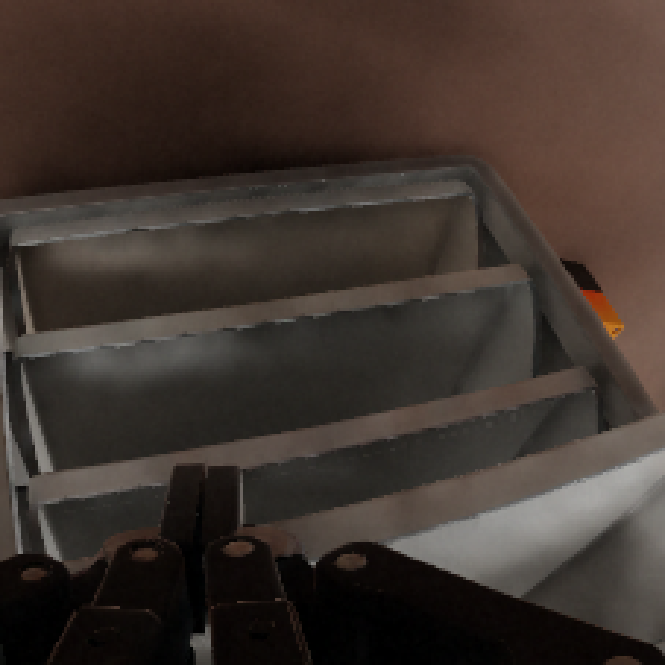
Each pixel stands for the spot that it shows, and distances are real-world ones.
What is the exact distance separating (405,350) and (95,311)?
0.174 meters

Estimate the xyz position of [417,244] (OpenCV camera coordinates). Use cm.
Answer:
(5.2, -5.3, 43.3)

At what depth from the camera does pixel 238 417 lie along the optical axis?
15.26 inches

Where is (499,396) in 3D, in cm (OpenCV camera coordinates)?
(7.3, 2.9, 30.8)

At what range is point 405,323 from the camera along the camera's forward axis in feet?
1.208

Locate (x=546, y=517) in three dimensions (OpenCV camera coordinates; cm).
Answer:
(8.0, 6.9, 25.4)

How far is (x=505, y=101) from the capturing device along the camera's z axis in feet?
1.257

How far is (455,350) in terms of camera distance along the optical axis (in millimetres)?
409

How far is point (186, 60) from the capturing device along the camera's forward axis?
304 millimetres

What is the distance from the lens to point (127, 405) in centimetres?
34.5

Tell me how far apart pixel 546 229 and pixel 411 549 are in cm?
32.9

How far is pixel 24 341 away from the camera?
280 mm

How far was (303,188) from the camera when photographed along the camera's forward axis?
36.7cm

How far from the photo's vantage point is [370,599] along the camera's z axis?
10.4 centimetres

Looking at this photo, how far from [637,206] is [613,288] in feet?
0.338

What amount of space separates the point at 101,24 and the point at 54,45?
0.023 metres

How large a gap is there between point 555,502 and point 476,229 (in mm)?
197

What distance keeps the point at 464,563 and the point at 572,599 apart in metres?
0.131
